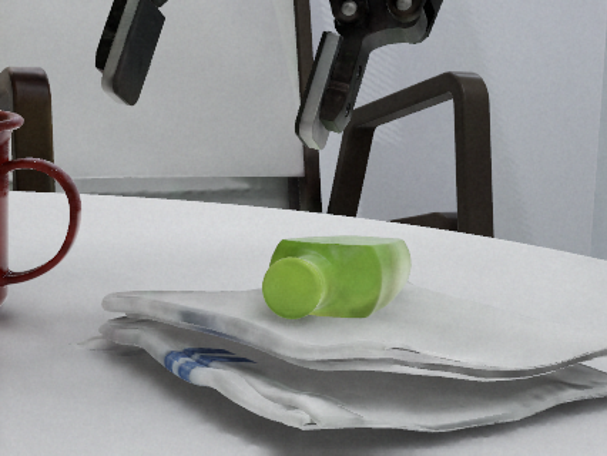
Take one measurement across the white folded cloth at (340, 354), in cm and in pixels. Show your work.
True size ≈ 18.5 cm
Endpoints: (102, 352), (598, 358)
Size in pixels = √((598 - 102)² + (358 - 352)²) = 496 px
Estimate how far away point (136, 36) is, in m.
0.475
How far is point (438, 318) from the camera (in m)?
0.514
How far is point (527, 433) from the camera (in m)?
0.442
